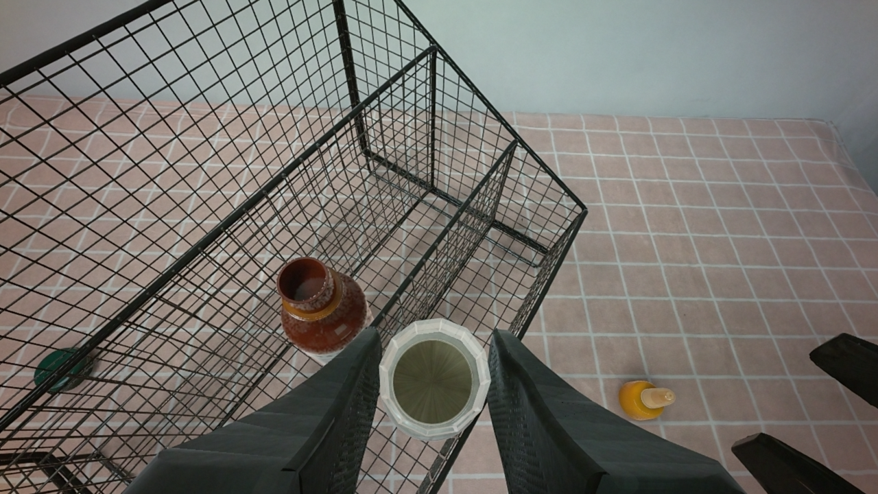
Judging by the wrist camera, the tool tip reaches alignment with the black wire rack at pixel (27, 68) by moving up.
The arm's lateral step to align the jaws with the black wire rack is 16.1 centimeters left.
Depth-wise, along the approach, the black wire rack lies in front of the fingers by 5.5 centimeters.
